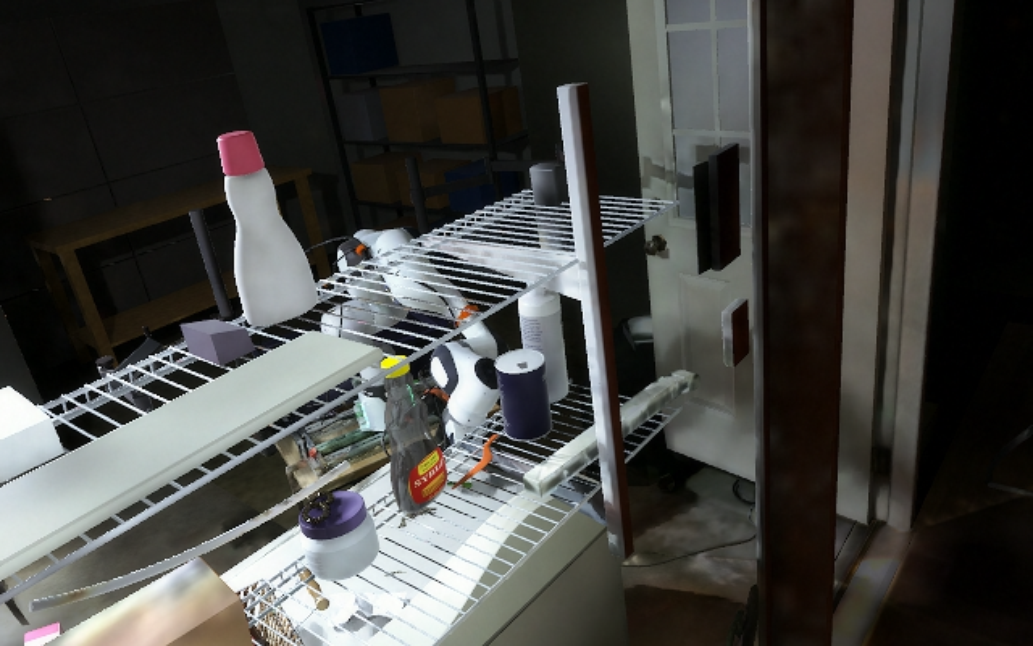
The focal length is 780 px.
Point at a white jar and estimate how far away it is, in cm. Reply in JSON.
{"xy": [352, 548], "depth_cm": 105.6}
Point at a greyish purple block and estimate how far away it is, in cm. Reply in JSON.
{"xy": [221, 346], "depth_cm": 85.1}
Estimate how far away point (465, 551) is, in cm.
136.3
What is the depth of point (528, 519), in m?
1.393
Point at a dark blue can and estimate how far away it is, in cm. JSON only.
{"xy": [523, 365], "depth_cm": 130.1}
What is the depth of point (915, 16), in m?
1.902
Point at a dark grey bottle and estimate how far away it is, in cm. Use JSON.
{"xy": [414, 459], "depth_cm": 116.2}
